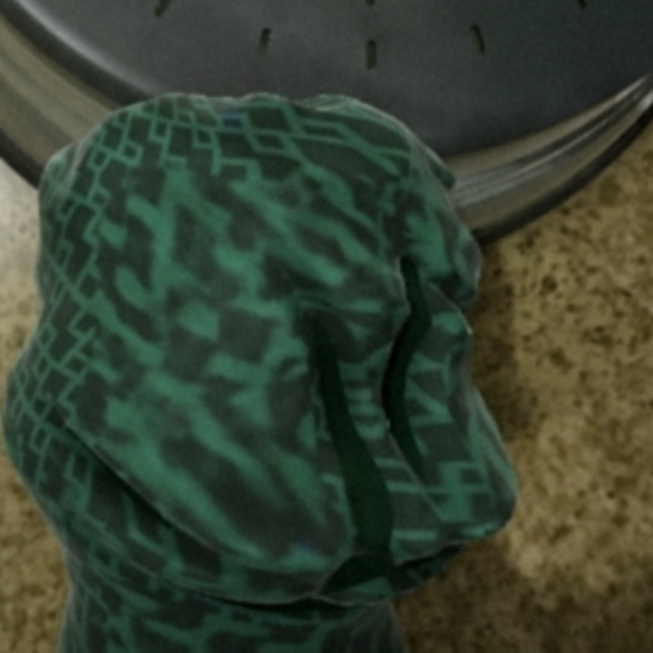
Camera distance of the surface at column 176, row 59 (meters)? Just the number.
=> 0.169
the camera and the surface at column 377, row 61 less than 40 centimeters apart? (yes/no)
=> Yes
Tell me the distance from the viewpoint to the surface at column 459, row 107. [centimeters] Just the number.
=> 17.9
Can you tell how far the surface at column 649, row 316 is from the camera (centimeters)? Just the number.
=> 27.9
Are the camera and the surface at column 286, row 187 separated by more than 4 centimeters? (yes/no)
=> Yes
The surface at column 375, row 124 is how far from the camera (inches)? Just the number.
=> 4.7
